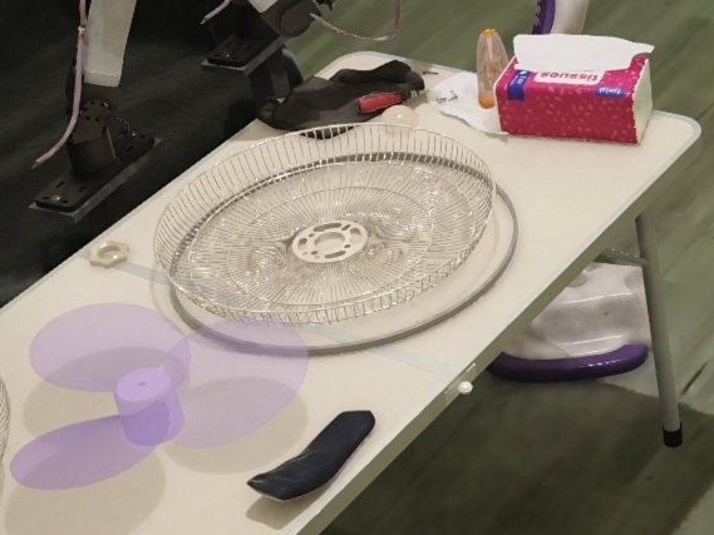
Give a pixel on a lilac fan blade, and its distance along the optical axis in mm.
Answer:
(256, 353), 2033 mm

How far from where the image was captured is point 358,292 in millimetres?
2213

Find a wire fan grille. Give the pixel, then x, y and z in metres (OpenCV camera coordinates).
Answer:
(9, 409), at (-0.386, 0.158, 2.010)

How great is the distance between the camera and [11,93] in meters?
3.18

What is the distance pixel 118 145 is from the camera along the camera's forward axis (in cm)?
255.6

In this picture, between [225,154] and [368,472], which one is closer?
[368,472]

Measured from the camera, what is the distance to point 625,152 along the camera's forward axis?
7.807ft

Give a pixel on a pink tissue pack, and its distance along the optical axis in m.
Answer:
(615,109), 2.367 m

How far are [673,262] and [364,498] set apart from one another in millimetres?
743

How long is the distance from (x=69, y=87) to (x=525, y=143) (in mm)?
626

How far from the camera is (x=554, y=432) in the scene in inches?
109.02

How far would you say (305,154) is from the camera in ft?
8.26

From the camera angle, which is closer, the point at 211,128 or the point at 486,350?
the point at 486,350

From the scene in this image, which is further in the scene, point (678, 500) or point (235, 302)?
point (678, 500)

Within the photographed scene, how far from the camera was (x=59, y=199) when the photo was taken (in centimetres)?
247.6

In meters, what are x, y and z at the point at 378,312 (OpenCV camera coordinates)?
(0.026, 0.054, 2.170)

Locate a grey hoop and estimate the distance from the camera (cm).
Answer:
[471,297], 214.4 cm

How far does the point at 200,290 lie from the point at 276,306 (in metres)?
0.10

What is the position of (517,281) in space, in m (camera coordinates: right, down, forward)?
(0.195, 0.017, 2.175)

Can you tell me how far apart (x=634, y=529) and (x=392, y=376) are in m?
0.67

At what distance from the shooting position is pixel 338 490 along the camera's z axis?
6.267 ft

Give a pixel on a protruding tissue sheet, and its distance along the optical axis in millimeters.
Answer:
[609,55], 2405 millimeters
